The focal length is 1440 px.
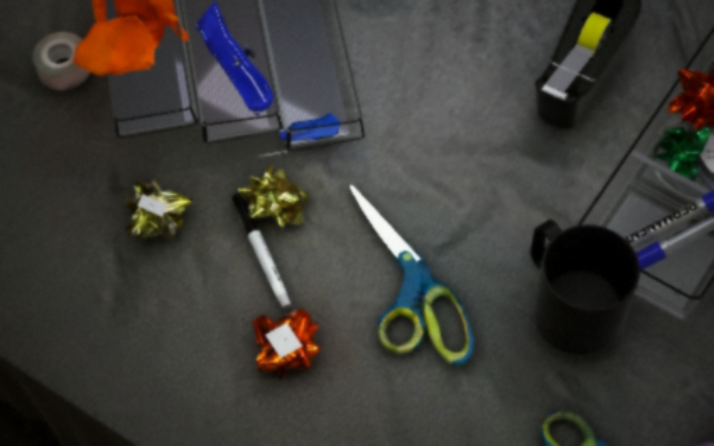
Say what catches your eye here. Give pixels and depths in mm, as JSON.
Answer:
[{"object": "green bow", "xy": [692, 144], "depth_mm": 1322}, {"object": "gold bow", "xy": [154, 218], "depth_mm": 1326}, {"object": "black mug", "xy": [607, 264], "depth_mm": 1271}, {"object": "orange cloth", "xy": [127, 42], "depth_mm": 1340}, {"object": "scissors", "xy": [406, 258], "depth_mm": 1327}]

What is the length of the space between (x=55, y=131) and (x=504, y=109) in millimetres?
445

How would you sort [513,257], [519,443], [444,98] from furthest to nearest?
[444,98] → [513,257] → [519,443]

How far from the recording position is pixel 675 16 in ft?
4.788

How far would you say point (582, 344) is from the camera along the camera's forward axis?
1254mm

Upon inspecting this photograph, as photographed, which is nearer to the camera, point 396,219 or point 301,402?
point 301,402

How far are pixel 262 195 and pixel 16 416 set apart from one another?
0.859 meters

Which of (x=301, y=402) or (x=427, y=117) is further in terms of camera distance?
(x=427, y=117)

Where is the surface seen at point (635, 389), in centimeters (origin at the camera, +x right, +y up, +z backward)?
(24.6, -14.7, -127.1)

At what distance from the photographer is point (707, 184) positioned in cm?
134.4

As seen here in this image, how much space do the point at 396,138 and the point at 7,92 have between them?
1.295 ft

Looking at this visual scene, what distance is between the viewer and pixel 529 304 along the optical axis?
4.312ft

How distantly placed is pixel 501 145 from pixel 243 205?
259 mm

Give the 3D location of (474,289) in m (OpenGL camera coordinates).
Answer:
(0.109, -0.061, -1.323)

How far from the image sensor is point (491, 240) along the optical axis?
134.8 centimetres

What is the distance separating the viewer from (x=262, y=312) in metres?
1.316

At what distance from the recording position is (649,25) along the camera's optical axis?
1.466 metres

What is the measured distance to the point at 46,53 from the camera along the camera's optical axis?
143.3 cm
